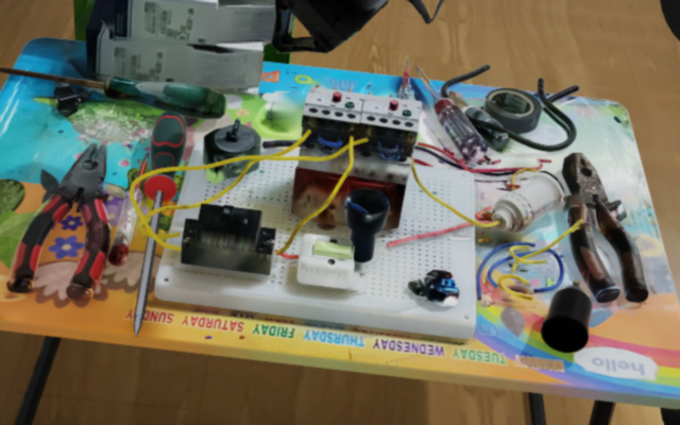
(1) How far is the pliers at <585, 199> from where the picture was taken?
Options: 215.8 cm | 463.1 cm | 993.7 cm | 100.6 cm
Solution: 100.6 cm
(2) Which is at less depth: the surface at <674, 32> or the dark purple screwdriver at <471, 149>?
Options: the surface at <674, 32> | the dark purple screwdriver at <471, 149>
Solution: the surface at <674, 32>
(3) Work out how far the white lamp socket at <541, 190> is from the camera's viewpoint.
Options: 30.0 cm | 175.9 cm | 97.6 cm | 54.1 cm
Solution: 97.6 cm
